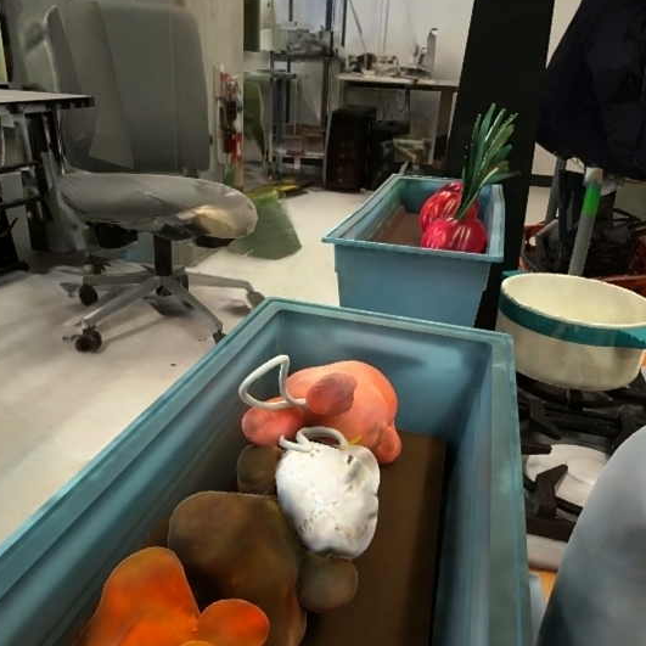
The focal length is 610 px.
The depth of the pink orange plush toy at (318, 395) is 16 centimetres.
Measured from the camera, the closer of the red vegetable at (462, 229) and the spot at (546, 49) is the red vegetable at (462, 229).
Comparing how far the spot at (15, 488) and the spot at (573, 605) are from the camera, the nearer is the spot at (573, 605).
